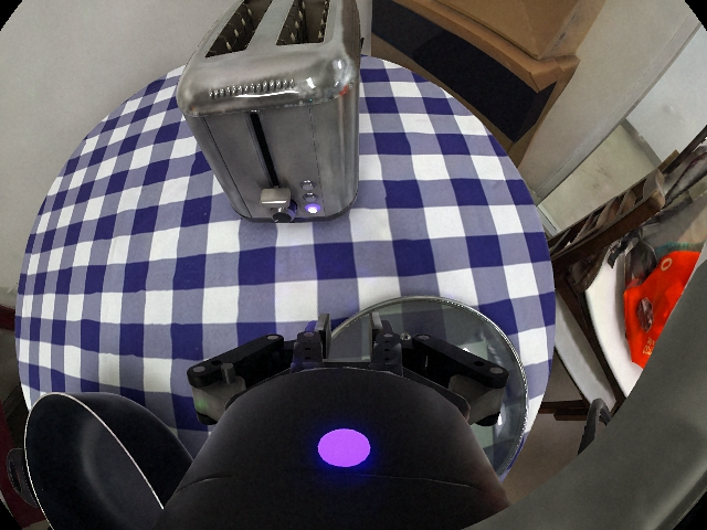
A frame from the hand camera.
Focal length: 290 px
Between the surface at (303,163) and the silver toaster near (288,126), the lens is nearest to the silver toaster near (288,126).
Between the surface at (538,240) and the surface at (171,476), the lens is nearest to the surface at (171,476).
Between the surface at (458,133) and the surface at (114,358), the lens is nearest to the surface at (114,358).
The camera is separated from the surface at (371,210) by 13.0 inches.
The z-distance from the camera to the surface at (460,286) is 12.0 inches.
